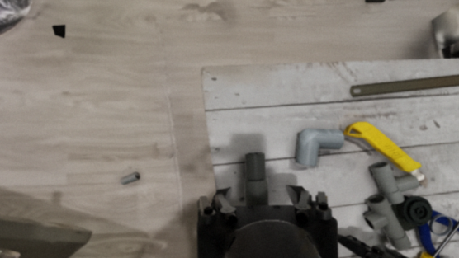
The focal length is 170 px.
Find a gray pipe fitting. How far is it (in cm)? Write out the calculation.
Position in the image: (255, 173)
Edge pixels: (244, 179), (267, 178)
Span in the image = √((267 - 244)² + (179 - 178)²) = 23 px
Real span ≈ 3.3 cm
Distance = focal length × real span / span in the image = 170 × 3.3 / 23 = 24.4 cm
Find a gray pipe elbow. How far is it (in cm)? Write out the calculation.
Position in the image: (306, 138)
Edge pixels: (297, 146), (340, 148)
Span in the image = √((340 - 297)² + (148 - 146)²) = 43 px
Real span ≈ 6.2 cm
Distance = focal length × real span / span in the image = 170 × 6.2 / 43 = 24.5 cm
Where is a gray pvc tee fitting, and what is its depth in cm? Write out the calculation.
Position in the image: (376, 201)
Edge pixels: (374, 230), (397, 218)
Span in the image = √((397 - 374)² + (230 - 218)²) = 26 px
Real span ≈ 3.6 cm
Distance = focal length × real span / span in the image = 170 × 3.6 / 26 = 23.5 cm
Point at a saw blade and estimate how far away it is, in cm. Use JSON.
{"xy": [410, 85], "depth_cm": 26.4}
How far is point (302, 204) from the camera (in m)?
0.121
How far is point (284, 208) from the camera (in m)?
0.132
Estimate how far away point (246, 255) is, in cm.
6.7
